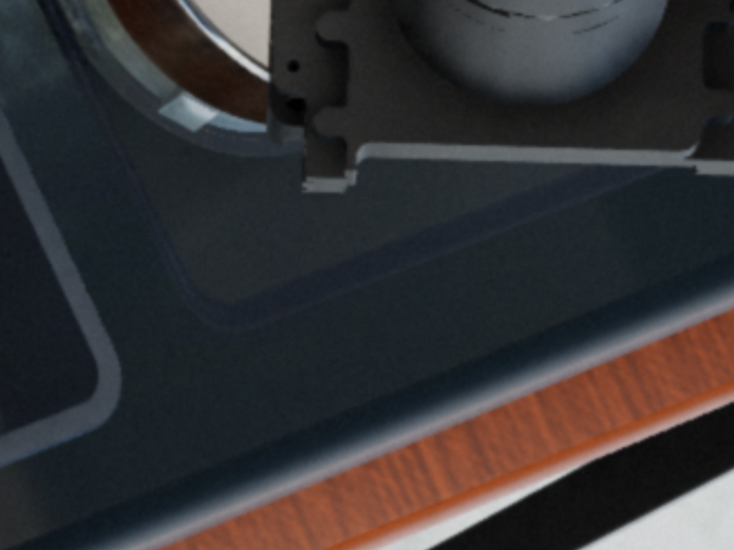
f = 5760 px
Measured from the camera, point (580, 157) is 3.8 feet away.
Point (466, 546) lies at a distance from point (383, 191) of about 1.6 feet.
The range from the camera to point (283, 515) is 4.2 feet.
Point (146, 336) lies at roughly 4.0 feet from the camera.
